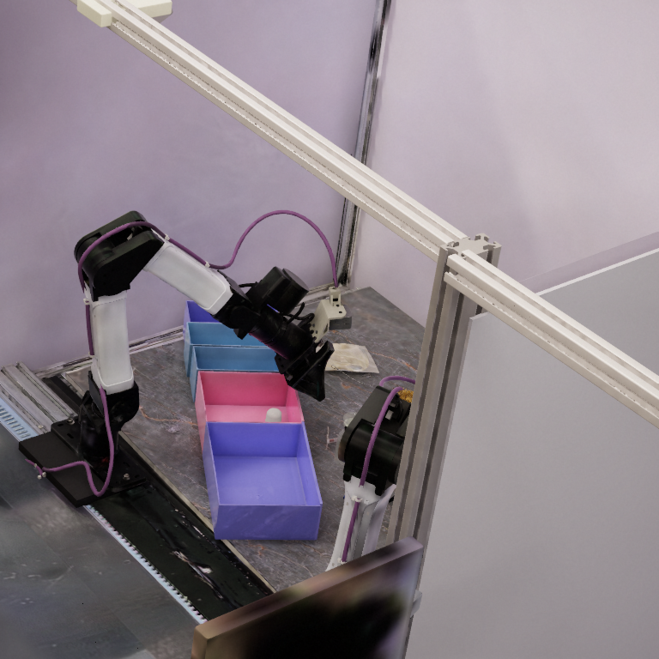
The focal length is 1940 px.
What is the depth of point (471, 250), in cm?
195.6
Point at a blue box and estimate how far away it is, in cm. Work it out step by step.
Position in the image: (242, 478)
Edge pixels: (206, 481), (317, 480)
Size in the image = √((317 - 206)² + (481 - 480)²) = 111 px
Actual size ≈ 18.7 cm
Depth = focal length · actual size / size in the image = 1940 · 18.7 / 111 = 326.8 cm
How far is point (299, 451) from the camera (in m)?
3.29
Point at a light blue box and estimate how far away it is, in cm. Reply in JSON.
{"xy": [256, 356], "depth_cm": 346.2}
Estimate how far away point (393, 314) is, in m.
3.75
